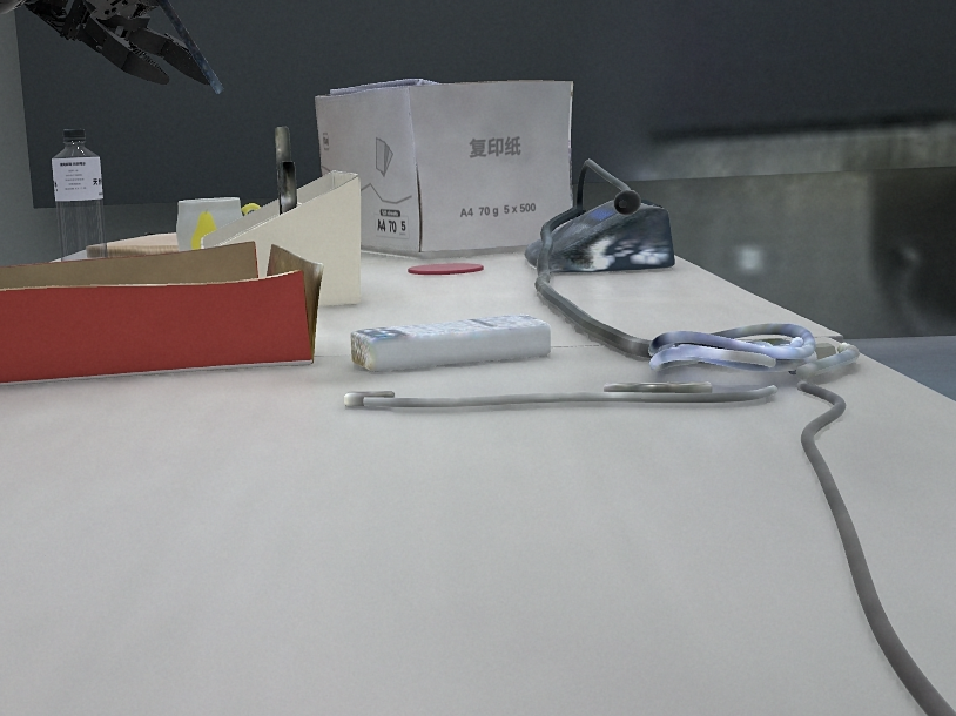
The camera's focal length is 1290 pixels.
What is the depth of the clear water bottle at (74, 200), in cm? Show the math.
Actual span ~ 6.3 cm
Edges: (56, 202), (103, 198)
Apparent span = sqrt((103 - 56)**2 + (202 - 198)**2) = 47 px
Depth = focal length * actual span / apparent span = 1290 * 6.3 / 47 = 172.9 cm
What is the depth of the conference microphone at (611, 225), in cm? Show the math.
Actual span ~ 10.7 cm
Edges: (611, 176), (611, 271)
Apparent span = 271 - 176 = 95 px
Depth = focal length * actual span / apparent span = 1290 * 10.7 / 95 = 145.3 cm
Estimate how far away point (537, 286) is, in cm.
127.8
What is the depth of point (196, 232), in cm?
170.7
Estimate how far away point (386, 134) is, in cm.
171.4
